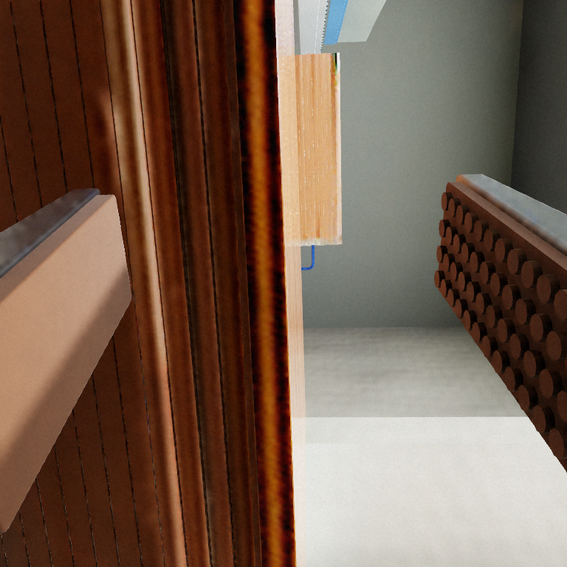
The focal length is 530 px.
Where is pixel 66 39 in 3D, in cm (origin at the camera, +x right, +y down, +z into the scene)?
(-6.6, -7.4, 16.2)

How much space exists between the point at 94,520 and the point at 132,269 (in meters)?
0.102

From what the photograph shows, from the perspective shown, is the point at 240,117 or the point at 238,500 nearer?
the point at 240,117

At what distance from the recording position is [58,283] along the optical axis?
0.066 metres

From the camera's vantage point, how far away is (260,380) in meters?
0.124

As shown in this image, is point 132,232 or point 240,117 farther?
point 132,232

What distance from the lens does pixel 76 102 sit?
0.545 ft

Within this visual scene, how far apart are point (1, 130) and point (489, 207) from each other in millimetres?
156

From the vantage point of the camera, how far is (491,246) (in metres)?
0.072

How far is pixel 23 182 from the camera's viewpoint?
173mm

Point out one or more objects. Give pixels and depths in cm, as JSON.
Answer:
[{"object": "brown wood panel", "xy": [263, 167], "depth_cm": 11.4}]

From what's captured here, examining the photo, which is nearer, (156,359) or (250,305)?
(250,305)

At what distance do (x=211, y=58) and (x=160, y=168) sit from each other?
37mm

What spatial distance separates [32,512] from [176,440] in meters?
0.066

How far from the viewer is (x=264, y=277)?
0.390ft

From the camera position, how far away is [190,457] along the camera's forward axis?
7.73 inches

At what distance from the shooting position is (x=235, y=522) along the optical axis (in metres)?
0.206

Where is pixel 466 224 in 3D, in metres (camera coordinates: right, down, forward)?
(0.028, -0.009, 0.080)
